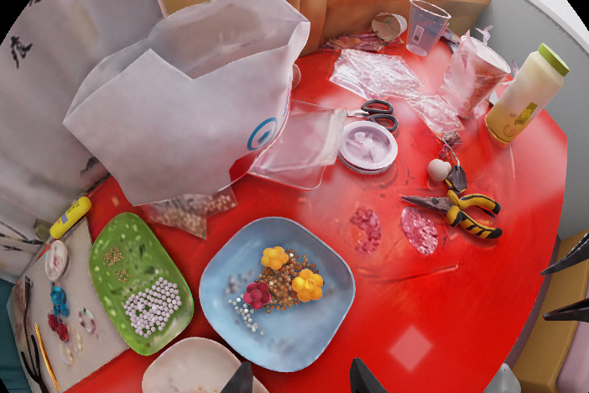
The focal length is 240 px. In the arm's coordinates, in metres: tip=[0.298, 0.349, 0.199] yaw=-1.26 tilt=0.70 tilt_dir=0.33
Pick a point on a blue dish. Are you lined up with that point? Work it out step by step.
Blue dish: at (298, 335)
Spot straight below the gripper: (300, 333)
Gap right in the picture ≈ -0.003 m
Gap up in the picture ≈ -0.001 m
Picture right, in the arm's axes = (cos(yaw), sin(yaw)) = (cos(-1.26), sin(-1.26)) = (0.306, -0.952)
Picture up, in the arm's axes = (-sin(yaw), cos(yaw)) = (0.952, 0.306)
Move = gap right × picture right + gap up × picture up = -0.003 × (0.306, -0.952) + (-0.001) × (0.952, 0.306) = (-0.002, 0.003) m
New position = tip + move = (0.298, 0.349) + (-0.002, 0.003) = (0.296, 0.352) m
Length of the move = √((-0.002)² + 0.003²) = 0.004 m
Lined up (within 0.02 m)? 0.004 < 0.02, so yes
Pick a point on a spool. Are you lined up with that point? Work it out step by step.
Spool: at (376, 152)
Spot straight below the gripper: (300, 333)
Gap right in the picture ≈ 0.098 m
Gap up in the picture ≈ 0.214 m
Picture right, in the arm's axes = (cos(yaw), sin(yaw)) = (cos(-1.26), sin(-1.26)) = (0.306, -0.952)
Picture up, in the arm's axes = (-sin(yaw), cos(yaw)) = (0.952, 0.306)
Move = gap right × picture right + gap up × picture up = 0.098 × (0.306, -0.952) + 0.214 × (0.952, 0.306) = (0.234, -0.028) m
New position = tip + move = (0.298, 0.349) + (0.234, -0.028) = (0.532, 0.321) m
Length of the move = √(0.234² + (-0.028)²) = 0.236 m
Lined up (within 0.02 m)? 0.236 ≥ 0.02, so no
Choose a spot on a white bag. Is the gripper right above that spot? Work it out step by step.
White bag: at (170, 96)
Spot straight below the gripper: (300, 333)
Gap right in the picture ≈ -0.116 m
Gap up in the picture ≈ 0.192 m
Picture right, in the arm's axes = (cos(yaw), sin(yaw)) = (cos(-1.26), sin(-1.26)) = (0.306, -0.952)
Picture up, in the arm's axes = (-sin(yaw), cos(yaw)) = (0.952, 0.306)
Move = gap right × picture right + gap up × picture up = -0.116 × (0.306, -0.952) + 0.192 × (0.952, 0.306) = (0.147, 0.169) m
New position = tip + move = (0.298, 0.349) + (0.147, 0.169) = (0.445, 0.518) m
Length of the move = √(0.147² + 0.169²) = 0.224 m
Lined up (within 0.02 m)? 0.224 ≥ 0.02, so no
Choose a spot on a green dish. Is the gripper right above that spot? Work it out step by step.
Green dish: at (135, 235)
Spot straight below the gripper: (300, 333)
Gap right in the picture ≈ -0.212 m
Gap up in the picture ≈ 0.098 m
Picture right, in the arm's axes = (cos(yaw), sin(yaw)) = (cos(-1.26), sin(-1.26)) = (0.306, -0.952)
Picture up, in the arm's axes = (-sin(yaw), cos(yaw)) = (0.952, 0.306)
Move = gap right × picture right + gap up × picture up = -0.212 × (0.306, -0.952) + 0.098 × (0.952, 0.306) = (0.028, 0.232) m
New position = tip + move = (0.298, 0.349) + (0.028, 0.232) = (0.326, 0.581) m
Length of the move = √(0.028² + 0.232²) = 0.234 m
Lined up (within 0.02 m)? 0.234 ≥ 0.02, so no
